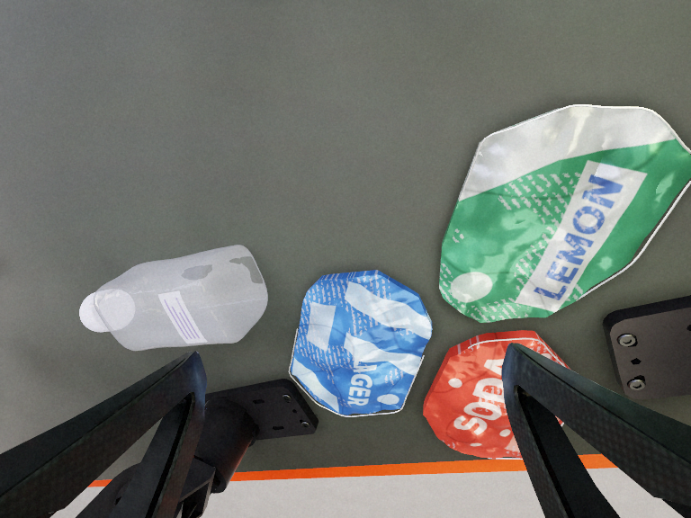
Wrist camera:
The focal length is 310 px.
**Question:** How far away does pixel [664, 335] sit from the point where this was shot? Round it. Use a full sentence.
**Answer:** Seen from the camera, pixel [664, 335] lies at a depth of 0.19 m.

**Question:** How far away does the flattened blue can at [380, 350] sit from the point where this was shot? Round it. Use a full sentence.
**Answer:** Seen from the camera, the flattened blue can at [380, 350] lies at a depth of 0.25 m.

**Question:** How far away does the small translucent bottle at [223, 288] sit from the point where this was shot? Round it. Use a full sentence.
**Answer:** Seen from the camera, the small translucent bottle at [223, 288] lies at a depth of 0.21 m.

